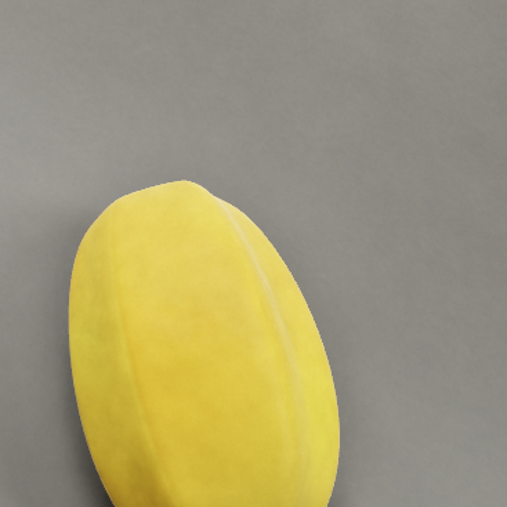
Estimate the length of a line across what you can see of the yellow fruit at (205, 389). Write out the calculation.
True size ≈ 5.2 cm
Endpoints: (83, 426), (325, 354)
Size in the image = √((325 − 83)² + (426 − 354)²) = 252 px
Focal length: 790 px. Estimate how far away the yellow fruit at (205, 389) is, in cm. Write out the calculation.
Depth = focal length × true size / size in the image = 790 × 5.2 / 252 = 16.3 cm
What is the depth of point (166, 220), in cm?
16.1
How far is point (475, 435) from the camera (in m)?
0.199
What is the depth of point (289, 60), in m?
0.248
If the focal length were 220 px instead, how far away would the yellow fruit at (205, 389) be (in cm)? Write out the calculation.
Depth = focal length × true size / size in the image = 220 × 5.2 / 252 = 4.5 cm
